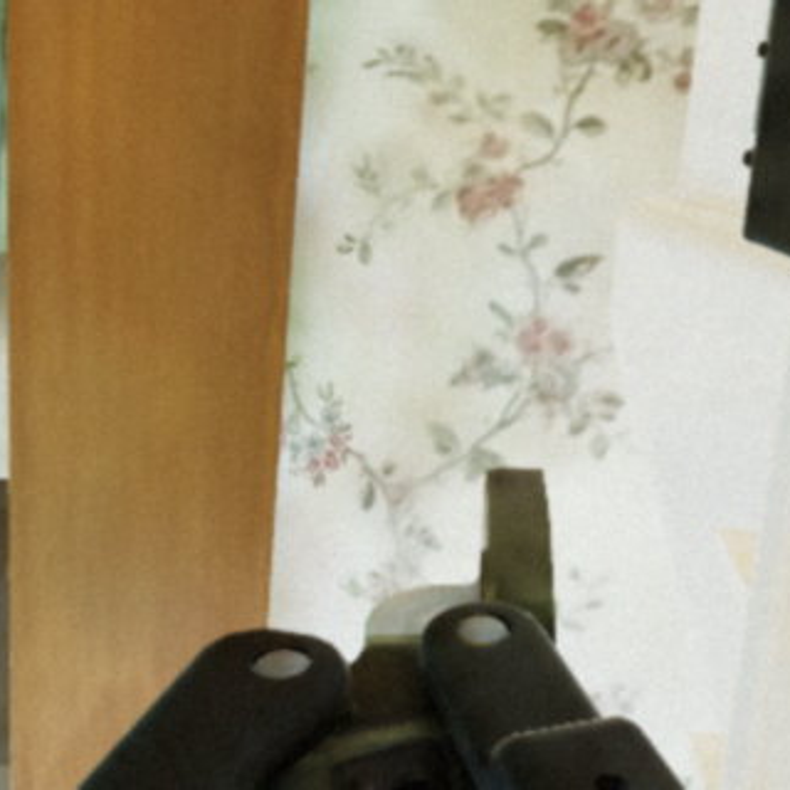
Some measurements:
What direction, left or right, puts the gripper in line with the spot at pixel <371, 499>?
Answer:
left
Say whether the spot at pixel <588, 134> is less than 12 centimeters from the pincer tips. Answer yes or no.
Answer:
no
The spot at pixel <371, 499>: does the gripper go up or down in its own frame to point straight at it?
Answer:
down
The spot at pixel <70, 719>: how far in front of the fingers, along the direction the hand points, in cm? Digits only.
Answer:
14.8
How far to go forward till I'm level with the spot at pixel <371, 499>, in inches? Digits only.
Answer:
10.6
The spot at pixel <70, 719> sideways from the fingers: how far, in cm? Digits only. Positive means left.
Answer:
14.1
